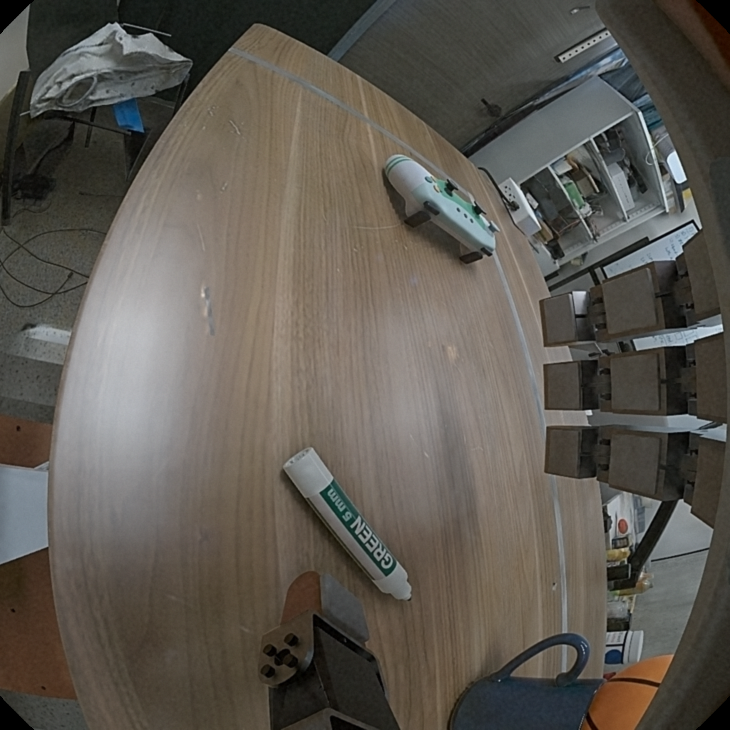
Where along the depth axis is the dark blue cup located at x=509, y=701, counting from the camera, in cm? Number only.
13.8

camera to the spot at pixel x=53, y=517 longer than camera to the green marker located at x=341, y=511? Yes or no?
no

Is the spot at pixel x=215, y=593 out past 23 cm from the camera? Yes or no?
no

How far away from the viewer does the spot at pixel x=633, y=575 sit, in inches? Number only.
21.7

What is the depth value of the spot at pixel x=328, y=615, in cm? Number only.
8.7

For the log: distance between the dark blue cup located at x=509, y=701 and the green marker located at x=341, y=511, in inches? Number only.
7.8

